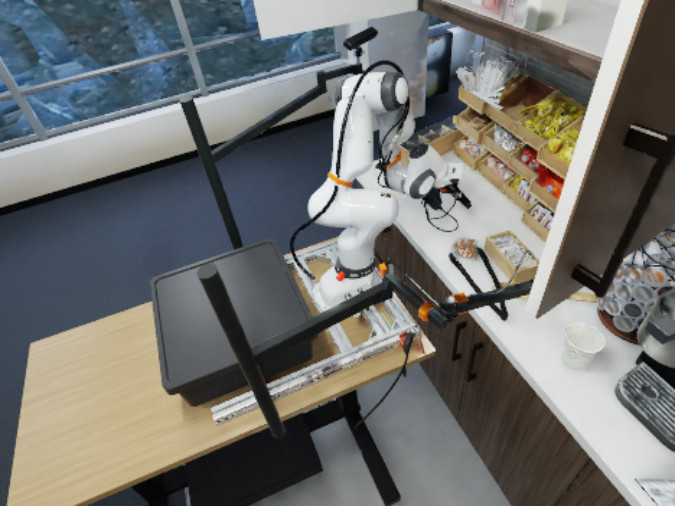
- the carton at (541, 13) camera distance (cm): 111.7
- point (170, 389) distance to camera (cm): 106.8
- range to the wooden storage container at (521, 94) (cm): 164.2
